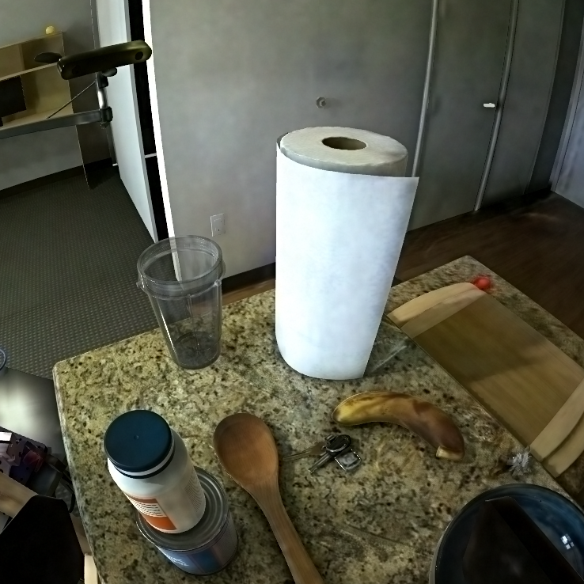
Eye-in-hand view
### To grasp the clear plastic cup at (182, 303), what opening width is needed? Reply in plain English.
My estimate is 89 mm.

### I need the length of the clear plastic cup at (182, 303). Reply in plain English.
Estimated 172 mm.

